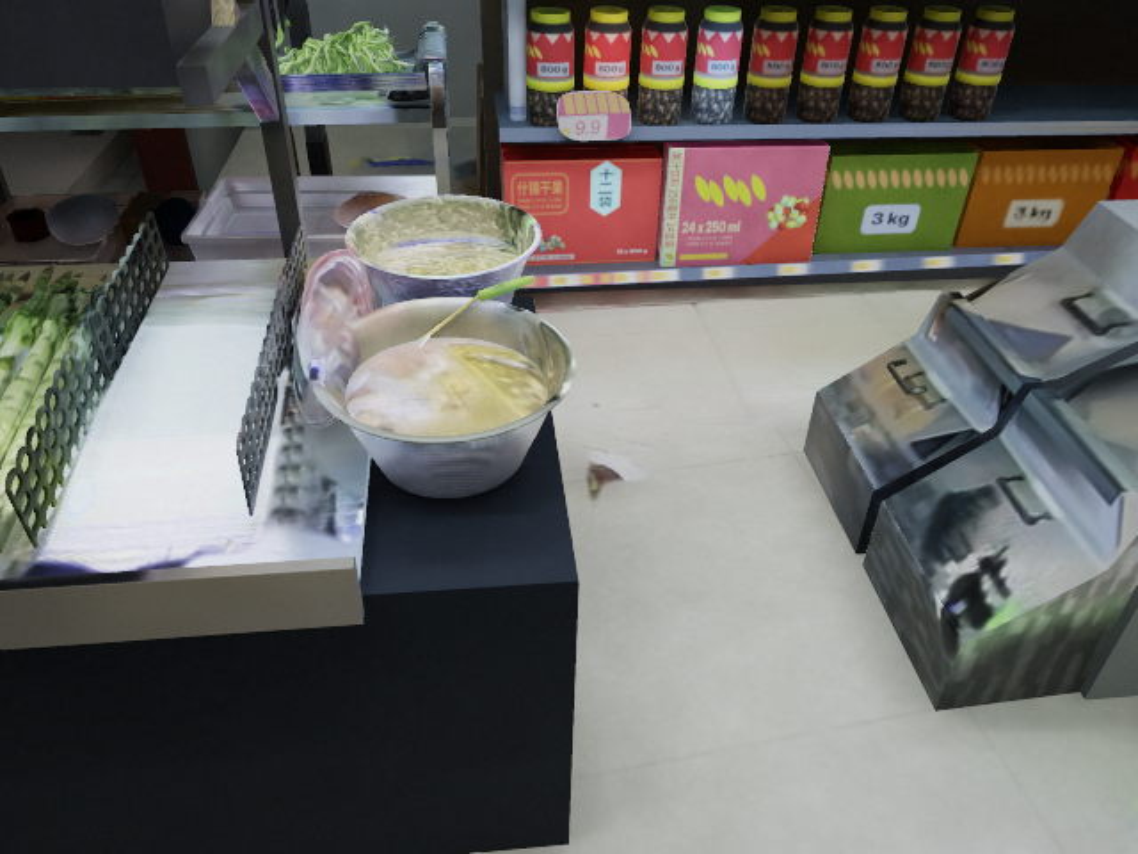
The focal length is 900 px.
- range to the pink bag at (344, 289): 1.34 meters
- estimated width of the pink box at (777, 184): 0.52 meters
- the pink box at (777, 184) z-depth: 2.83 meters
